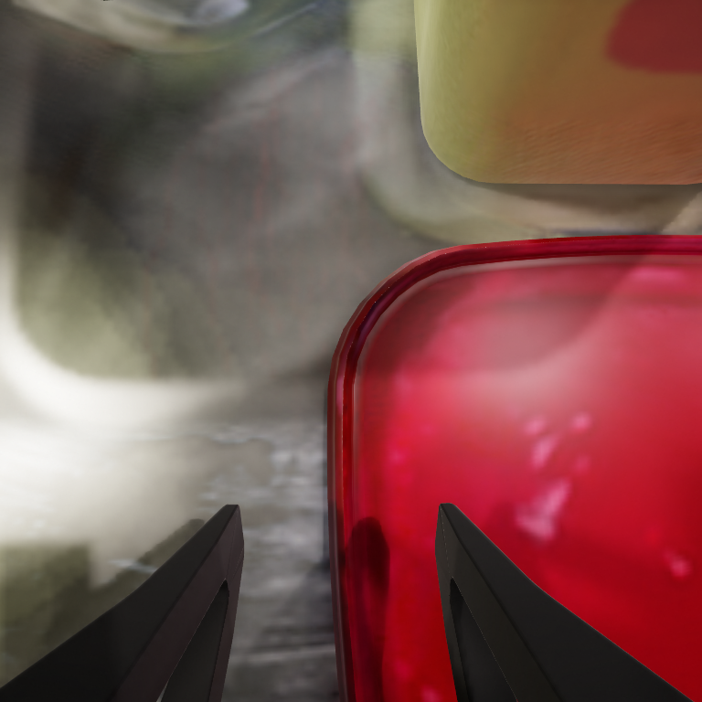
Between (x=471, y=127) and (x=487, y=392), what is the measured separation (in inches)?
2.89

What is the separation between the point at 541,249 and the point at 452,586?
10.1 centimetres

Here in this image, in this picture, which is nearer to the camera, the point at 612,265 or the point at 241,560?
the point at 241,560

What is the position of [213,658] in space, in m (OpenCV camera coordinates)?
(-0.025, 0.055, 0.086)

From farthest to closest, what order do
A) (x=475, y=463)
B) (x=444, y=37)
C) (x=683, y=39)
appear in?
1. (x=475, y=463)
2. (x=444, y=37)
3. (x=683, y=39)

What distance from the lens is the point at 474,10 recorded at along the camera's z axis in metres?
0.10

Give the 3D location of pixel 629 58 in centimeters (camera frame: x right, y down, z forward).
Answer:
(5.6, -5.9, 9.7)

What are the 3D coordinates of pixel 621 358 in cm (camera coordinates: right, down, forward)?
(8.1, 0.2, 14.5)

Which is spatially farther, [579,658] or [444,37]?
[444,37]

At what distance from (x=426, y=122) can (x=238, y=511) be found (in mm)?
125

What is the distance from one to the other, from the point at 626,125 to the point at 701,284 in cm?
6.1

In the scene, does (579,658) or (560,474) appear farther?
(560,474)

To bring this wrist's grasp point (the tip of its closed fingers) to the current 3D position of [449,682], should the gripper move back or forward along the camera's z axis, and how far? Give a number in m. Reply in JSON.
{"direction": "forward", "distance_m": 0.019}

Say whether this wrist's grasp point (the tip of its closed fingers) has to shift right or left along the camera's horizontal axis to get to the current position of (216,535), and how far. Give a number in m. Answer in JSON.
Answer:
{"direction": "left", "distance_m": 0.022}

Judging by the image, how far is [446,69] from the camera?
0.12 meters

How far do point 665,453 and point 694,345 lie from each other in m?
0.04

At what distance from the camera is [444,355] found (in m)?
0.14

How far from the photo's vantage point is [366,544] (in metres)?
0.13

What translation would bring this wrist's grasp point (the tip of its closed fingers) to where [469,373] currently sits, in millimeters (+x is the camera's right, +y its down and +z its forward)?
(37, -32, 35)

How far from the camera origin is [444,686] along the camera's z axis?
0.412ft

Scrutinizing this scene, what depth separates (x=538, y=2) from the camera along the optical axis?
0.280 feet

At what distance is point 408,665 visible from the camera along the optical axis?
0.13 metres

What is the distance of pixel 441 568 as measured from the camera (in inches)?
3.98

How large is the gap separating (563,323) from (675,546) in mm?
69

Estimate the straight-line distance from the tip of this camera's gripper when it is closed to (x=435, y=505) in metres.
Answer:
0.04

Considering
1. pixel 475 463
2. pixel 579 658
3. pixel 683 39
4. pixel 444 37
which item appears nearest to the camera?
pixel 579 658

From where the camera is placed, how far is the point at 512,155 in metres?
0.14
